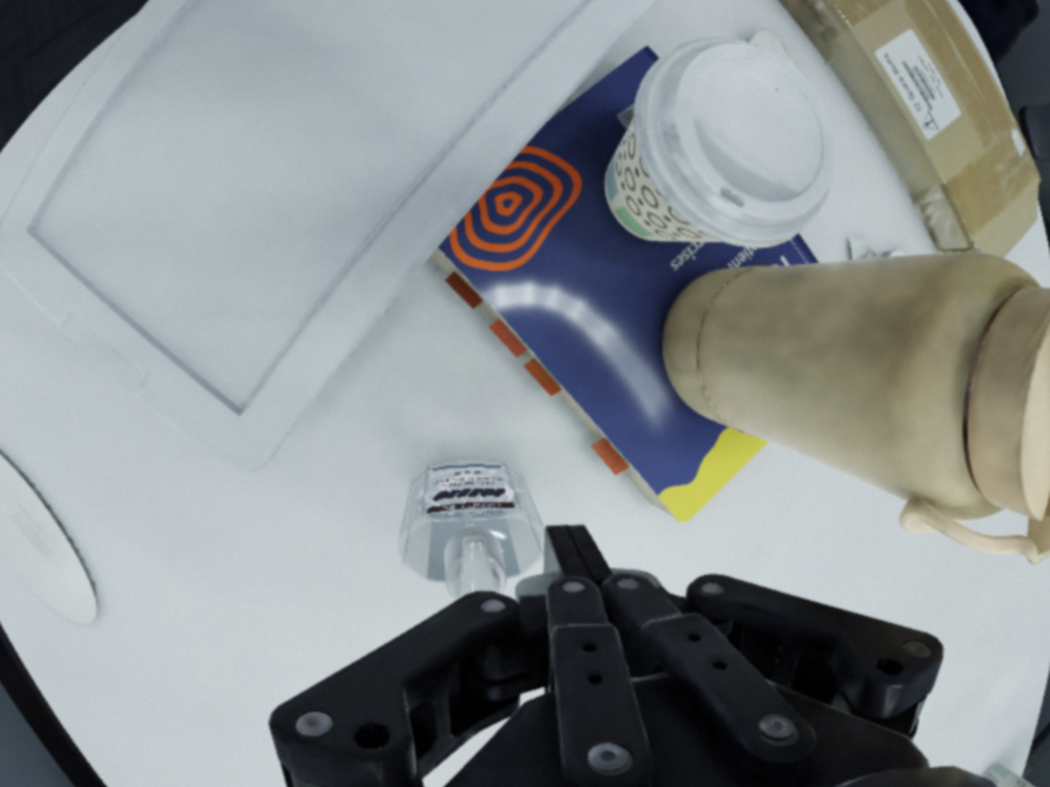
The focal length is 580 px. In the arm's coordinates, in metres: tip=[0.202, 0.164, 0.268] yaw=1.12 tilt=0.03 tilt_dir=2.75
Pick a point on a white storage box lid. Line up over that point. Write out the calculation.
White storage box lid: pixel (436, 4)
Going straight down, the gripper lands at: (500, 421)
Gap right in the picture ≈ -0.035 m
Gap up in the picture ≈ 0.220 m
Picture right, in the arm's axes = (cos(yaw), sin(yaw)) = (cos(1.12), sin(1.12)) = (0.436, 0.900)
Picture up, in the arm's axes = (-sin(yaw), cos(yaw)) = (-0.900, 0.436)
Move = gap right × picture right + gap up × picture up = -0.035 × (0.436, 0.900) + 0.220 × (-0.900, 0.436) = (-0.213, 0.064) m
Goal = tip + move = (0.202, 0.164) + (-0.213, 0.064) = (-0.011, 0.228) m
Length of the move = √((-0.213)² + 0.064²) = 0.222 m
Lined up to begin with (within 0.02 m)? 0.222 ≥ 0.02, so no
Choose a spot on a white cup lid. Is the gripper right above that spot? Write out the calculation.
White cup lid: pixel (752, 132)
Going straight down, the gripper lands at: (500, 421)
Gap right in the picture ≈ 0.084 m
Gap up in the picture ≈ 0.143 m
Picture right, in the arm's axes = (cos(yaw), sin(yaw)) = (cos(1.12), sin(1.12)) = (0.436, 0.900)
Picture up, in the arm's axes = (-sin(yaw), cos(yaw)) = (-0.900, 0.436)
Move = gap right × picture right + gap up × picture up = 0.084 × (0.436, 0.900) + 0.143 × (-0.900, 0.436) = (-0.092, 0.138) m
Goal = tip + move = (0.202, 0.164) + (-0.092, 0.138) = (0.110, 0.302) m
Length of the move = √((-0.092)² + 0.138²) = 0.166 m
Lined up (within 0.02 m)? 0.166 ≥ 0.02, so no
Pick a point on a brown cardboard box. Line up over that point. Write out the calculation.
Brown cardboard box: pixel (902, 45)
Going straight down, the gripper lands at: (500, 421)
Gap right in the picture ≈ 0.300 m
Gap up in the picture ≈ 0.284 m
Picture right, in the arm's axes = (cos(yaw), sin(yaw)) = (cos(1.12), sin(1.12)) = (0.436, 0.900)
Picture up, in the arm's axes = (-sin(yaw), cos(yaw)) = (-0.900, 0.436)
Move = gap right × picture right + gap up × picture up = 0.300 × (0.436, 0.900) + 0.284 × (-0.900, 0.436) = (-0.125, 0.394) m
Goal = tip + move = (0.202, 0.164) + (-0.125, 0.394) = (0.077, 0.558) m
Length of the move = √((-0.125)² + 0.394²) = 0.413 m
Lined up to begin with (within 0.02 m)? 0.413 ≥ 0.02, so no
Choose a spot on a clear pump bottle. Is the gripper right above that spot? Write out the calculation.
Clear pump bottle: pixel (489, 531)
Going straight down, the gripper lands at: (500, 421)
Gap right in the picture ≈ -0.016 m
Gap up in the picture ≈ -0.032 m
Picture right, in the arm's axes = (cos(yaw), sin(yaw)) = (cos(1.12), sin(1.12)) = (0.436, 0.900)
Picture up, in the arm's axes = (-sin(yaw), cos(yaw)) = (-0.900, 0.436)
Move = gap right × picture right + gap up × picture up = -0.016 × (0.436, 0.900) + (-0.032) × (-0.900, 0.436) = (0.022, -0.028) m
Goal = tip + move = (0.202, 0.164) + (0.022, -0.028) = (0.224, 0.136) m
Length of the move = √(0.022² + (-0.028)²) = 0.036 m
Lined up (within 0.02 m)? 0.036 ≥ 0.02, so no
